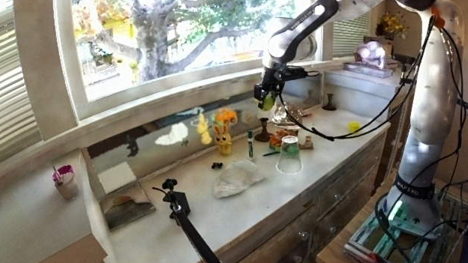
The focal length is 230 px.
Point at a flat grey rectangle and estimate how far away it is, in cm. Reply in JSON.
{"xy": [121, 211], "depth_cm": 62.1}
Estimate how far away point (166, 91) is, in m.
0.75
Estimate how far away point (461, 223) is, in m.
0.62
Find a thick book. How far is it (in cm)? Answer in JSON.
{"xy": [367, 70], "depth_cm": 126.9}
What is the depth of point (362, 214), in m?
0.73
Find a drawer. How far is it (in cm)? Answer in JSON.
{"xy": [325, 194], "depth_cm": 87.8}
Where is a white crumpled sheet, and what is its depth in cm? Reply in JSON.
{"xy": [229, 184], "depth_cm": 74.4}
